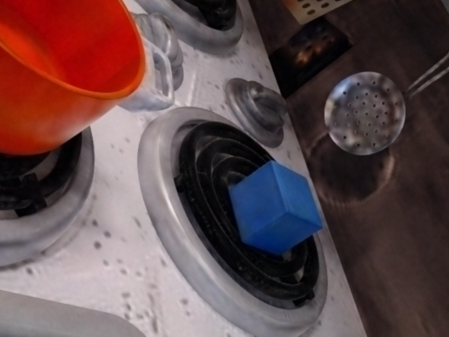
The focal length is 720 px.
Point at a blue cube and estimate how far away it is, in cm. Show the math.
Location: (288, 203)
Endpoints: (251, 173), (296, 244)
Size in the image = sqrt((296 - 251)^2 + (244 - 173)^2) = 84 px
True size ≈ 4.1 cm
Depth = focal length * true size / size in the image = 720 * 4.1 / 84 = 35.1 cm
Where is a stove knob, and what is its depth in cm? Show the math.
Location: (256, 94)
Endpoints: (244, 84), (284, 123)
Size in the image = sqrt((284 - 244)^2 + (123 - 84)^2) = 56 px
True size ≈ 3.7 cm
Depth = focal length * true size / size in the image = 720 * 3.7 / 56 = 47.6 cm
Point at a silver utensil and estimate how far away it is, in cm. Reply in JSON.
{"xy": [350, 141], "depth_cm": 40.8}
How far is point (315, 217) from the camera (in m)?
0.343
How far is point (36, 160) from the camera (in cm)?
26.0
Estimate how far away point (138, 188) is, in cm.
33.2
